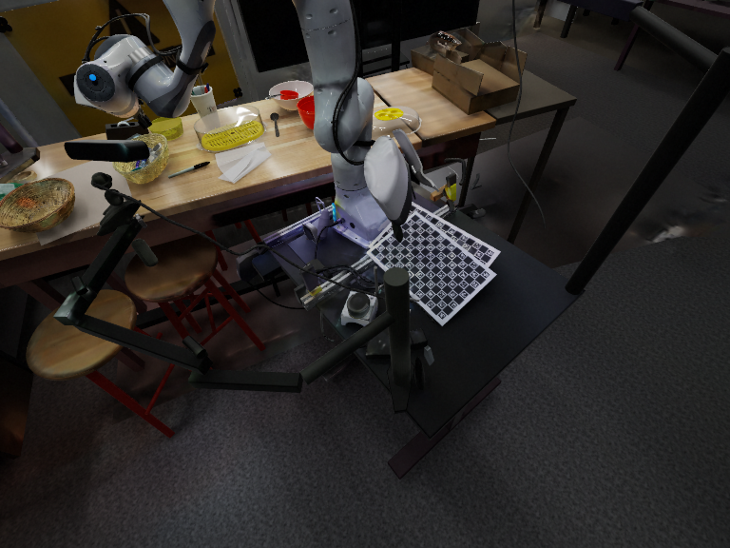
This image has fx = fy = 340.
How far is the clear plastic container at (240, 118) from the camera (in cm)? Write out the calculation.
Actual size ≈ 23.2 cm
Edge pixels: (198, 138), (261, 117)
Apparent size = sqrt((261 - 198)^2 + (138 - 117)^2) = 66 px
Distance = focal length * actual size / apparent size = 340 * 23.2 / 66 = 119.5 cm
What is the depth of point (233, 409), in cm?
159.4
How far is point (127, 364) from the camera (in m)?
1.685
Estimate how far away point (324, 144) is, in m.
0.807
